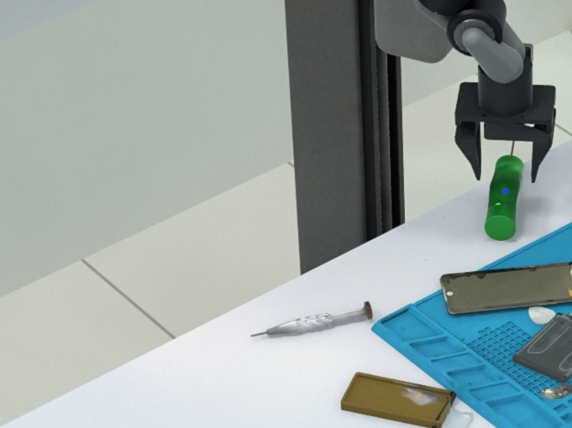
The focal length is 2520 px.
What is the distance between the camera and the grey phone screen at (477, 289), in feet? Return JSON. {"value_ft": 8.6}
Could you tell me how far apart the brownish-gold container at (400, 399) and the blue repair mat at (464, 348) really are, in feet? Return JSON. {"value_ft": 0.3}
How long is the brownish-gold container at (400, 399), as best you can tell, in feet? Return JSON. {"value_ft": 0.4}
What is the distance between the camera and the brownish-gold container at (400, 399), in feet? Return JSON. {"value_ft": 8.2}
